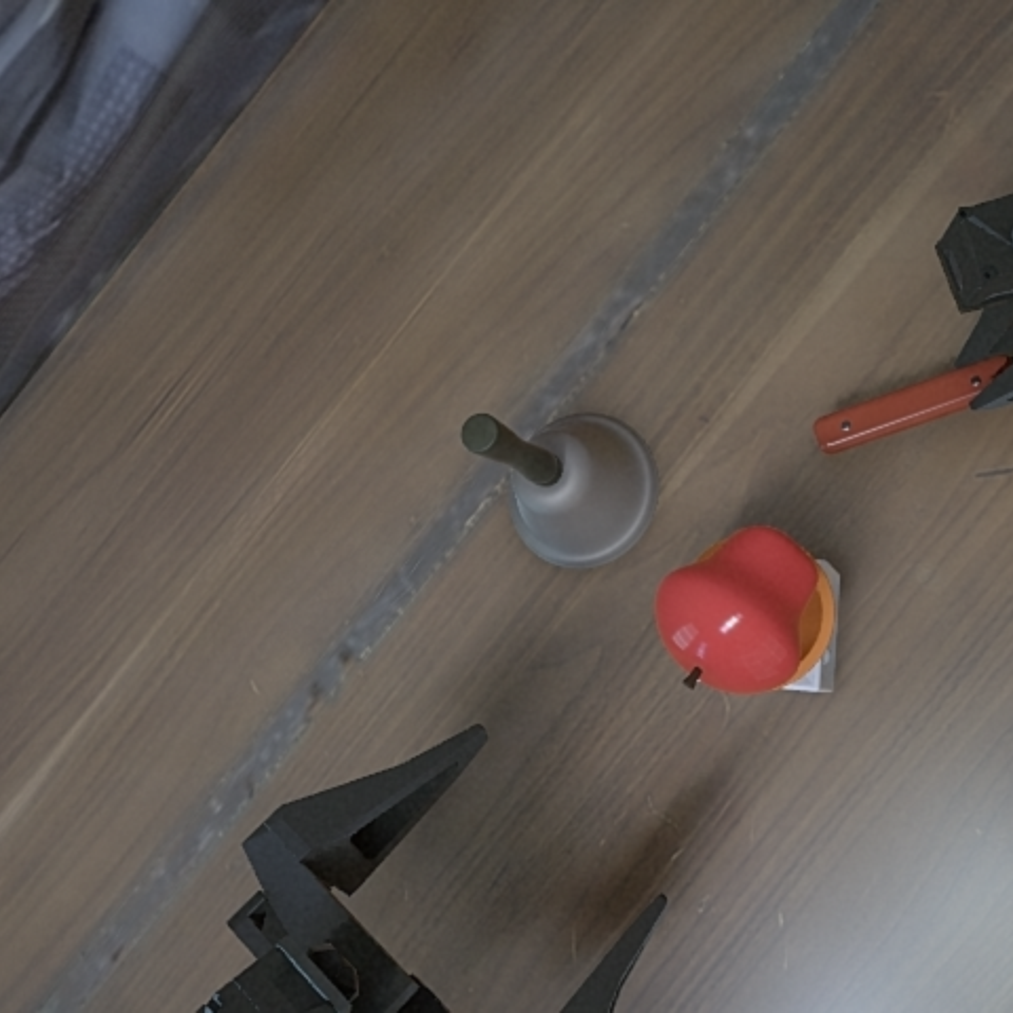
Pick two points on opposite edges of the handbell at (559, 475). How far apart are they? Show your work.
Actual size ≈ 7.4 cm
Edges: (558, 418), (561, 567)
Size in pixels = √((561 - 558)² + (567 - 418)²) = 149 px
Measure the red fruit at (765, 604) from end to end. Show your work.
Actual size ≈ 6.0 cm
Edges: (669, 650), (818, 579)
Size in pixels = √((818 - 669)² + (650 - 579)²) = 165 px
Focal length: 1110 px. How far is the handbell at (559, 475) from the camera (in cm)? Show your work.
Distance = focal length × actual size / size in pixels = 1110 × 7.4 / 149 = 55.1 cm
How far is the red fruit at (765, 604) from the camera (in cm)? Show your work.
Distance = focal length × actual size / size in pixels = 1110 × 6.0 / 165 = 40.4 cm
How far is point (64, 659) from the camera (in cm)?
61.5
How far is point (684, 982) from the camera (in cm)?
49.4
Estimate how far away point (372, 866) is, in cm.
40.7
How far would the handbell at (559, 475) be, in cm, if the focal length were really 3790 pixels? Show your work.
Distance = focal length × actual size / size in pixels = 3790 × 7.4 / 149 = 188.2 cm
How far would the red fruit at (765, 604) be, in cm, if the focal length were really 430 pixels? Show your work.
Distance = focal length × actual size / size in pixels = 430 × 6.0 / 165 = 15.6 cm
